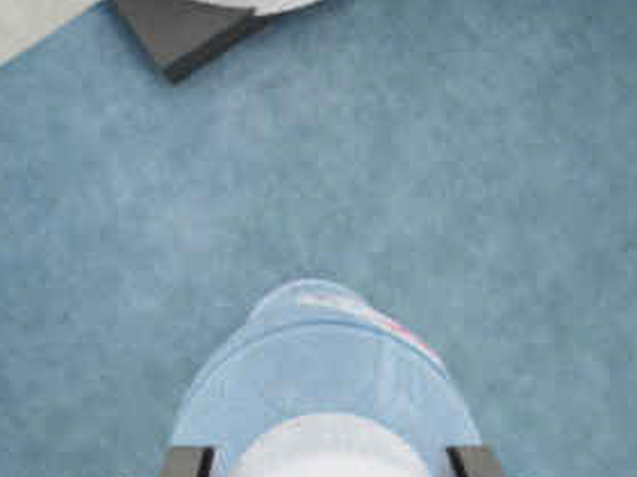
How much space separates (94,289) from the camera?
0.268m

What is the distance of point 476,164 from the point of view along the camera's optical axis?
277 mm

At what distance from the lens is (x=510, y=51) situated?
27.9 cm

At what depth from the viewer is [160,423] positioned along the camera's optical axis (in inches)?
10.56

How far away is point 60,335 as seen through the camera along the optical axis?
267 mm

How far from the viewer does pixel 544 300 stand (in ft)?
0.909

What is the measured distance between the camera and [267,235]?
272mm

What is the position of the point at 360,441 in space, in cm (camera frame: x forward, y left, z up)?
(8.0, -0.5, -2.5)

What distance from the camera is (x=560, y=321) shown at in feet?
0.910

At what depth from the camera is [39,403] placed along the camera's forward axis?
10.48 inches

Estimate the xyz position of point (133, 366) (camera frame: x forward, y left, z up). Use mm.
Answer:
(268, 82, -55)

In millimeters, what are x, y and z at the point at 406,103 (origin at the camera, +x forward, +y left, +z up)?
(276, -40, 64)
